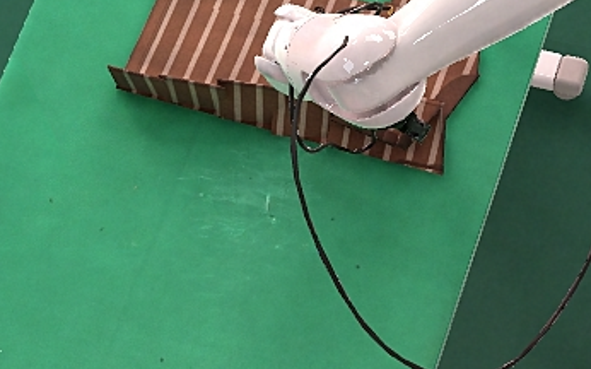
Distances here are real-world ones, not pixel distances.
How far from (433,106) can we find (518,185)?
0.83 meters

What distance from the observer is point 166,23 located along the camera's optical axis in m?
4.48

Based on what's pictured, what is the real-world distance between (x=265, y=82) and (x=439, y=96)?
0.673 feet

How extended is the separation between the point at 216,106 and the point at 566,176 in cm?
90.5

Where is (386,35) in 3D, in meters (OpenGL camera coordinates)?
(0.090, 0.147, -3.718)

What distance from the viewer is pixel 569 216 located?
5133 mm

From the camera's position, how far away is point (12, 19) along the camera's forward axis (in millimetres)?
5340

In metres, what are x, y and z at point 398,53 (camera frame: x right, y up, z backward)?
(0.102, 0.129, -3.716)

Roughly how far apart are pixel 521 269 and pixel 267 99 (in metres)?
0.83

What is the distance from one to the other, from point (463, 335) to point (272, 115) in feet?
2.45

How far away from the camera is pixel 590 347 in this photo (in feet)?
16.44

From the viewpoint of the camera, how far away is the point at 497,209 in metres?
5.14

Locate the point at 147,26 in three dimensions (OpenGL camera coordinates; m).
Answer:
(-0.175, 0.187, -4.479)

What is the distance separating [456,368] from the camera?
196.65 inches

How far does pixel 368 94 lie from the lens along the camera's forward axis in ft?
12.20

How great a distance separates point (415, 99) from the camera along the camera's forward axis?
373.8 cm

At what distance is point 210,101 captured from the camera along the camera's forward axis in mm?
4385
